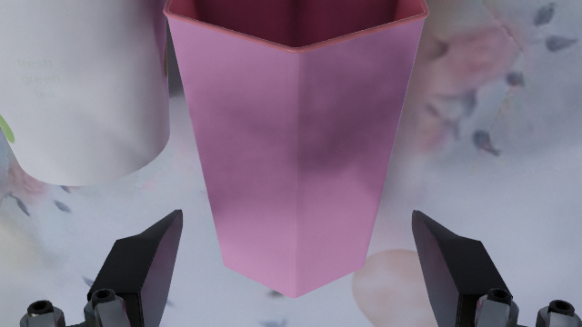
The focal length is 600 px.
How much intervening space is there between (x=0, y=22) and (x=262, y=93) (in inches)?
2.62

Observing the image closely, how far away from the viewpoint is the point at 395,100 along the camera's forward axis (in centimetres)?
15.8

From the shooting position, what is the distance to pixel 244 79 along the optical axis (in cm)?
14.4

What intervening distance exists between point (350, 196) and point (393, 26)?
5.5 cm

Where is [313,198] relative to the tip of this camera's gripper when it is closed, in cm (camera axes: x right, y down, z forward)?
(0.4, -0.7, -4.0)

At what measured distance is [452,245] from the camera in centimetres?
16.5

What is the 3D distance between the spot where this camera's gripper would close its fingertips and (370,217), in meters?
0.029

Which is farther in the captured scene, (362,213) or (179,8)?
(362,213)

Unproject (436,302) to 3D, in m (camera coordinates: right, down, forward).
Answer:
(0.040, 0.038, 0.167)

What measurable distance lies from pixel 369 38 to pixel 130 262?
0.271 ft

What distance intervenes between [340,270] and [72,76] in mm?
103

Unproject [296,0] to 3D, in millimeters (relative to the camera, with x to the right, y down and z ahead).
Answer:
(2, -53, 197)

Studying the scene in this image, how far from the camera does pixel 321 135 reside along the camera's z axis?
15.2 centimetres

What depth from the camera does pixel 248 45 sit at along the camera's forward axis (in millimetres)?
136

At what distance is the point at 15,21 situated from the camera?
0.482ft

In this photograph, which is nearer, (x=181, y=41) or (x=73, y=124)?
(x=181, y=41)

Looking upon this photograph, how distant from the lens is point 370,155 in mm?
168

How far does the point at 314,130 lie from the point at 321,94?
1.1cm

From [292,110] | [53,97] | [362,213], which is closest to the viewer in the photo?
[292,110]

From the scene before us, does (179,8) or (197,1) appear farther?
(197,1)

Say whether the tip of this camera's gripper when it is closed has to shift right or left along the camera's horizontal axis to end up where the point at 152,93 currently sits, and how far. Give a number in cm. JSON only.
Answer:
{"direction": "left", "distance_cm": 4.4}

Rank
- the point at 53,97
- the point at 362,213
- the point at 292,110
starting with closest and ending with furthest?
the point at 292,110 → the point at 53,97 → the point at 362,213

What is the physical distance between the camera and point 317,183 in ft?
0.537

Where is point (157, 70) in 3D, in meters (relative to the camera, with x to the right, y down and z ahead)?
(-0.040, -0.028, 0.181)

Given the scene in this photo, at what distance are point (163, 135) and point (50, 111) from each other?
0.040 metres

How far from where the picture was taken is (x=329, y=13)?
0.633 feet

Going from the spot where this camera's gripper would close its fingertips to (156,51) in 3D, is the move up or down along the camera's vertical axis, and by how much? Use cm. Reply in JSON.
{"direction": "up", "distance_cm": 4.9}
